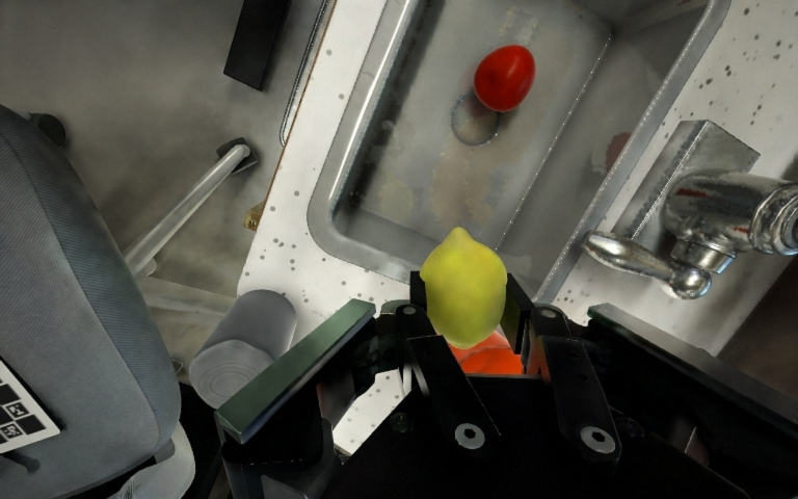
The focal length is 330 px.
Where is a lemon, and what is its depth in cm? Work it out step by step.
Pixel: (475, 313)
Edges: (426, 258), (499, 321)
Apparent size = √((499 − 426)² + (321 − 258)²) = 96 px
Real size ≈ 4.2 cm
Depth = focal length × real size ÷ apparent size = 330 × 4.2 ÷ 96 = 14.4 cm
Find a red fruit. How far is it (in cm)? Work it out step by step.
Pixel: (504, 85)
Edges: (485, 56), (525, 96)
Apparent size = √((525 − 485)² + (96 − 56)²) = 57 px
Real size ≈ 3.9 cm
Depth = focal length × real size ÷ apparent size = 330 × 3.9 ÷ 57 = 22.6 cm
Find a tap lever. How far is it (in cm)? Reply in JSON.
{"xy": [632, 257], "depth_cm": 20.1}
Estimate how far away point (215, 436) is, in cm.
77.6
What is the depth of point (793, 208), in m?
0.158
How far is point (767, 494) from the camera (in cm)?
6.6
